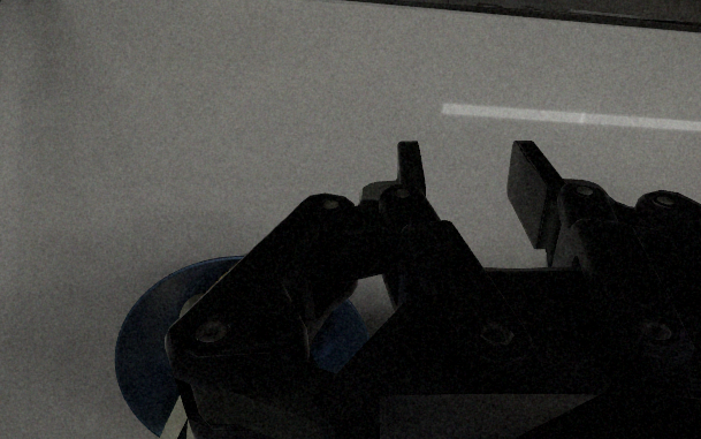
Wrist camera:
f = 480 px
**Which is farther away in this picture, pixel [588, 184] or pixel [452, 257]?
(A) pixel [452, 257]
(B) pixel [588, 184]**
B

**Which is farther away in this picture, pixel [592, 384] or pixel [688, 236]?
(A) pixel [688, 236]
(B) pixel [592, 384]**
A

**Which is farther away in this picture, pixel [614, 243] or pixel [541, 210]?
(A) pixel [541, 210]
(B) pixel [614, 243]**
A

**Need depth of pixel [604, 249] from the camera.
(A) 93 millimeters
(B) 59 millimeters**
A

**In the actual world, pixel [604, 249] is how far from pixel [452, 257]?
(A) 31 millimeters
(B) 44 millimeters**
A

